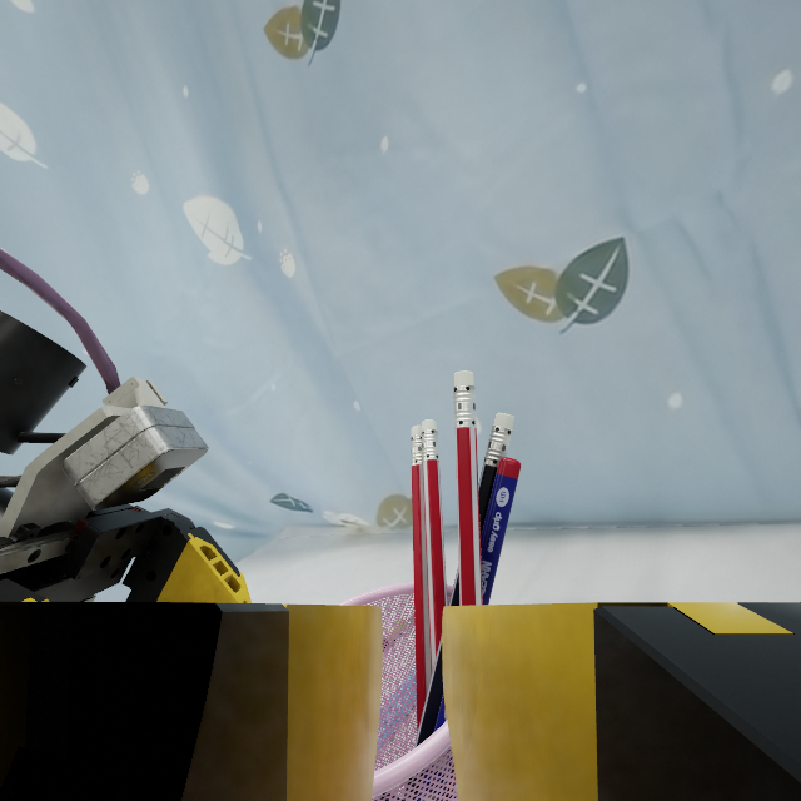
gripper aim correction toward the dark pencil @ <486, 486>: 2.7 cm to the right and 1.8 cm up
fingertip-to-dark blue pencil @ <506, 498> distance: 7.8 cm
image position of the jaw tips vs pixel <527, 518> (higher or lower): lower
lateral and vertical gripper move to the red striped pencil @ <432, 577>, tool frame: 1.0 cm to the right and 1.8 cm down
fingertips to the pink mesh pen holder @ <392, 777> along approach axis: 2.7 cm
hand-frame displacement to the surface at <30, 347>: 18.5 cm to the left, 7.7 cm up and 14.2 cm forward
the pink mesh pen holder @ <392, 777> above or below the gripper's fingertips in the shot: below
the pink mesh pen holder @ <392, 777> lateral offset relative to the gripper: 0.4 cm to the left
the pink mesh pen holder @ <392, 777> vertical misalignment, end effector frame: 4.2 cm down
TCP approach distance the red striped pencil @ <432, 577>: 9.2 cm
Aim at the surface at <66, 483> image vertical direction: up
